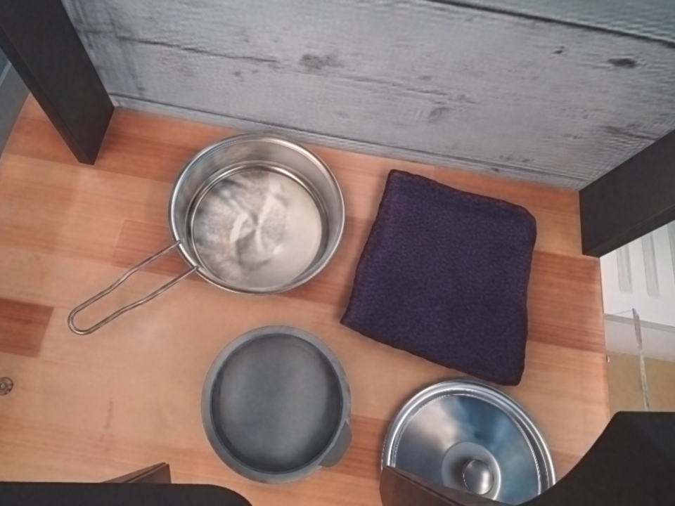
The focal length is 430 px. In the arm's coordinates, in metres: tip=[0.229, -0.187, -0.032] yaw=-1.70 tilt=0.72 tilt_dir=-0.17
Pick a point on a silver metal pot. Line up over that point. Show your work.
Silver metal pot: at (242, 244)
Where the gripper would land: (273, 459)
Gap right in the picture ≈ -0.021 m
Gap up in the picture ≈ 0.114 m
Picture right, in the arm's axes = (cos(yaw), sin(yaw)) = (cos(-1.70), sin(-1.70)) = (-0.129, -0.992)
Picture up, in the arm's axes = (-sin(yaw), cos(yaw)) = (0.992, -0.129)
Move = gap right × picture right + gap up × picture up = -0.021 × (-0.129, -0.992) + 0.114 × (0.992, -0.129) = (0.116, 0.006) m
Target = tip + move = (0.229, -0.187) + (0.116, 0.006) = (0.345, -0.181) m
Length of the move = √(0.116² + 0.006²) = 0.116 m
Lined up before moving (within 0.02 m)? 0.116 ≥ 0.02, so no
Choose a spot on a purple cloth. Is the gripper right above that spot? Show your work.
Purple cloth: at (426, 306)
Where the gripper would land: (273, 459)
Gap right in the picture ≈ 0.088 m
Gap up in the picture ≈ 0.077 m
Picture right, in the arm's axes = (cos(yaw), sin(yaw)) = (cos(-1.70), sin(-1.70)) = (-0.129, -0.992)
Picture up, in the arm's axes = (-sin(yaw), cos(yaw)) = (0.992, -0.129)
Move = gap right × picture right + gap up × picture up = 0.088 × (-0.129, -0.992) + 0.077 × (0.992, -0.129) = (0.065, -0.097) m
Target = tip + move = (0.229, -0.187) + (0.065, -0.097) = (0.294, -0.284) m
Length of the move = √(0.065² + (-0.097)²) = 0.117 m
Lined up (within 0.02 m)? 0.117 ≥ 0.02, so no
